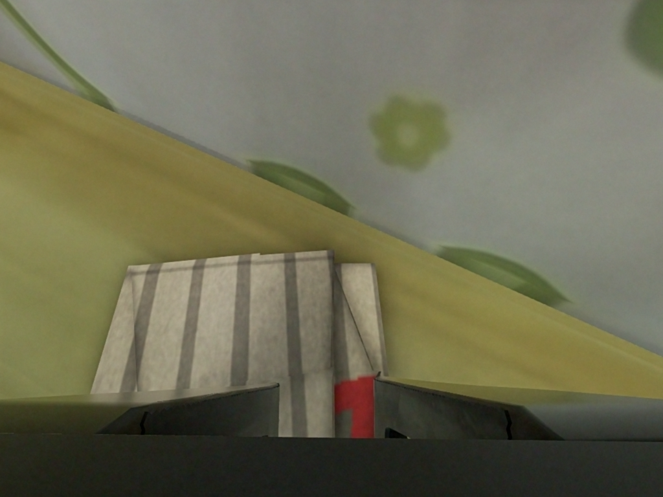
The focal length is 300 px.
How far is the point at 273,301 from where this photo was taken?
0.162 m

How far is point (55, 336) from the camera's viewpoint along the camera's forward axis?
6.47 inches

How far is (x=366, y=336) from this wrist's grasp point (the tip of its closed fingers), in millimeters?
77

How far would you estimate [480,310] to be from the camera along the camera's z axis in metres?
0.195

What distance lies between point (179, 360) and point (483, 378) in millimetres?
166

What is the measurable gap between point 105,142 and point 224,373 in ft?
0.685

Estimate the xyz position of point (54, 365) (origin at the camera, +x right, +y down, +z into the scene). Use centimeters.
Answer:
(-14.5, 6.1, 15.8)

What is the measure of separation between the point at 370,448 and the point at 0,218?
0.281 meters

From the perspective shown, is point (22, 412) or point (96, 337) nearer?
point (22, 412)

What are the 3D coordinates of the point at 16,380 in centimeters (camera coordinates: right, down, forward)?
(-16.0, 6.7, 15.3)

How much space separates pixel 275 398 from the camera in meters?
0.079

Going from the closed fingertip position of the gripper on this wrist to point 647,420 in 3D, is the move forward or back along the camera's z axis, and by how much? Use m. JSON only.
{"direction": "back", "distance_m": 0.068}

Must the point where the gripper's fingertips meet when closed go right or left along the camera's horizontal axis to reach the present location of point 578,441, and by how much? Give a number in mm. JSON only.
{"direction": "right", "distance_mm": 17}

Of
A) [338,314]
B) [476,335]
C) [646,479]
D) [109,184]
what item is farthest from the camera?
[109,184]

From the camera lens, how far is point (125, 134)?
9.41 inches

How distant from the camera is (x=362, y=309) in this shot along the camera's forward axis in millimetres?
173

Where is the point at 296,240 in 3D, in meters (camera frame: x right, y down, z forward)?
(-0.024, -0.006, 0.207)

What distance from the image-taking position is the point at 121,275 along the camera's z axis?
7.25 inches

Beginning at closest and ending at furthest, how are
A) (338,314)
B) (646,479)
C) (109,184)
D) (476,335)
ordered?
(646,479)
(338,314)
(476,335)
(109,184)

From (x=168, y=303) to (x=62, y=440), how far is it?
0.162m

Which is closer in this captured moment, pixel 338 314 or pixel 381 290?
pixel 338 314

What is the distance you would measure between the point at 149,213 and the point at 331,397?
0.170 m

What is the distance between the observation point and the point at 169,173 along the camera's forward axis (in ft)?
0.738

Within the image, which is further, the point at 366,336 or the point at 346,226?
the point at 346,226

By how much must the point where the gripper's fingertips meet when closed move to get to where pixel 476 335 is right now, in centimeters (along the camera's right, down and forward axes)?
(9.1, 0.8, 9.5)

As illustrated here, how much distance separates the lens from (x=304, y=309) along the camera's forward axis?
0.161 m

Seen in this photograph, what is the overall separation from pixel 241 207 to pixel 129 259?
0.078 m
